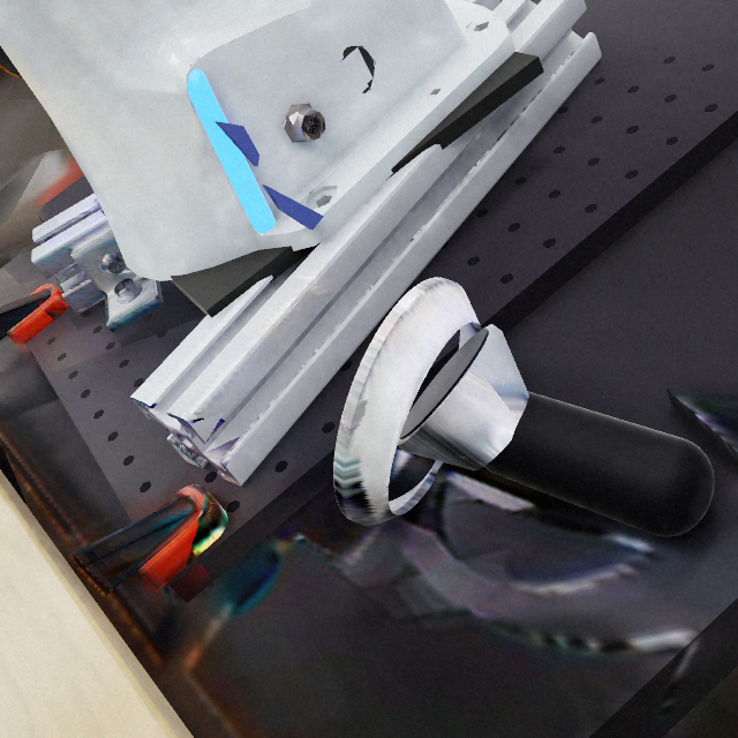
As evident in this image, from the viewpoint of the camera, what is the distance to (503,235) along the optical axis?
0.449 m

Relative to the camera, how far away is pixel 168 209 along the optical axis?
435 millimetres

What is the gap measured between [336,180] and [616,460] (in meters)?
0.197

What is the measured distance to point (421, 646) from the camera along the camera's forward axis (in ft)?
1.081

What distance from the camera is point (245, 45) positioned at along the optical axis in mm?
405

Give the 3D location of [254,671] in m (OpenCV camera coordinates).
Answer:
(-0.042, 0.110, 0.353)

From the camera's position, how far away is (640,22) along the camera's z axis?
20.85 inches

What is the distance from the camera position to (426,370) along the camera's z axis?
0.337 metres

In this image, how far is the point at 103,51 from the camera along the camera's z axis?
0.394m

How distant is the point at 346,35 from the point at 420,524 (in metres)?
0.218

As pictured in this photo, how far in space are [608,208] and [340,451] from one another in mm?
184

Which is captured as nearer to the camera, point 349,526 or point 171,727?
point 171,727

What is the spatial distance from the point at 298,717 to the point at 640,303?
0.208m

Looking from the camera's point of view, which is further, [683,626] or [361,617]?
[361,617]

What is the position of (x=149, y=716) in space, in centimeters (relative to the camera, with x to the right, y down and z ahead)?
(-5.7, 9.0, 25.3)

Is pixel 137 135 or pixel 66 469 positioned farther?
pixel 66 469

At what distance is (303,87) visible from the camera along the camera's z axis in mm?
427
